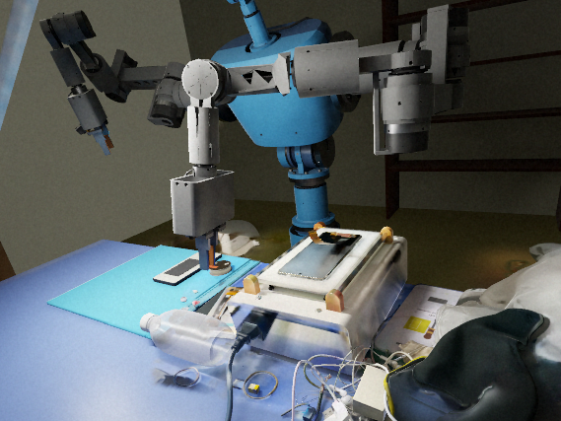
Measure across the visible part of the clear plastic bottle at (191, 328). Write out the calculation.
Real size ≈ 6.7 cm
Opposite edges: (182, 358), (197, 312)
Size in the image = √((197 - 182)² + (358 - 312)²) = 48 px
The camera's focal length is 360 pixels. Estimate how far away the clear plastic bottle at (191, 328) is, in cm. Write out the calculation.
Depth = focal length × real size / size in the image = 360 × 6.7 / 48 = 50.2 cm
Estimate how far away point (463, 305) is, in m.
0.44
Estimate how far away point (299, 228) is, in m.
1.10
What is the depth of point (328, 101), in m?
0.84
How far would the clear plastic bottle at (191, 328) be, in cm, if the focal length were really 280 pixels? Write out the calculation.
Depth = focal length × real size / size in the image = 280 × 6.7 / 48 = 39.1 cm
